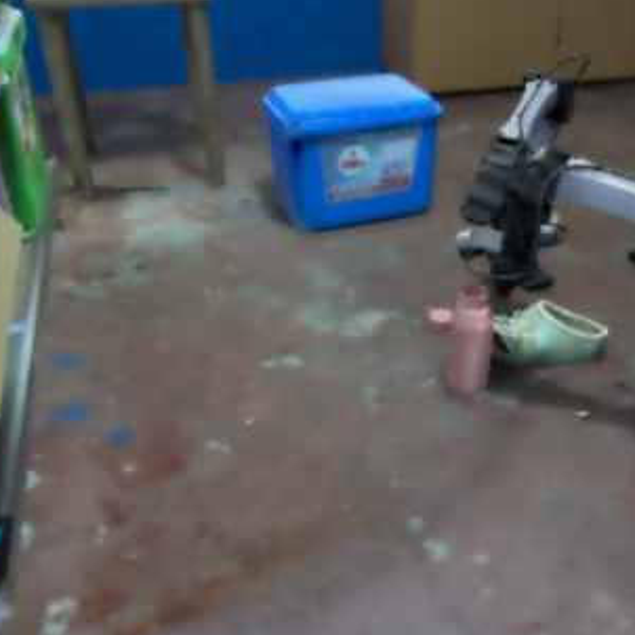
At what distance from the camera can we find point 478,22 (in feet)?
9.068

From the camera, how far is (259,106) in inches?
114.86

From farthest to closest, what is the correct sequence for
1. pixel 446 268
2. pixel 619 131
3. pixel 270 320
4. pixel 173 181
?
pixel 619 131
pixel 173 181
pixel 446 268
pixel 270 320

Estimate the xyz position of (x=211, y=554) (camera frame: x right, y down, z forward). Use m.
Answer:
(-0.156, 0.349, 1.155)

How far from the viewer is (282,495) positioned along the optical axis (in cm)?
125.0

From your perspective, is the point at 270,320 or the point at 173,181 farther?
the point at 173,181

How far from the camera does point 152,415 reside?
1.435 m

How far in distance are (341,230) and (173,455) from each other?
0.894 meters

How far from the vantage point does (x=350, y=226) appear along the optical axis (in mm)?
2036

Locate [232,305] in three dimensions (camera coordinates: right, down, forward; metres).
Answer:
(-0.186, -0.024, 1.746)

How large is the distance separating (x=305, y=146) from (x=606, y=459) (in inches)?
40.33

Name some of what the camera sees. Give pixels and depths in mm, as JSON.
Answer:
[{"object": "pale green clog", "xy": [581, 341], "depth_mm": 1485}, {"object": "pink bottle", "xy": [467, 331], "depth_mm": 1365}, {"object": "blue cooler box", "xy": [331, 106], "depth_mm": 1907}, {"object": "green storage box", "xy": [5, 118], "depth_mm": 1493}]

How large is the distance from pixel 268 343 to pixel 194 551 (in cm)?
54.7

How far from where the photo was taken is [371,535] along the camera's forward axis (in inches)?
46.08

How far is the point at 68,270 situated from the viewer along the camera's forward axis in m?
1.908

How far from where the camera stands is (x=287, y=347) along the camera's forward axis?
5.250 ft

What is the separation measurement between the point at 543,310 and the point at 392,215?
0.665 metres

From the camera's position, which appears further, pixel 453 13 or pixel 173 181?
pixel 453 13
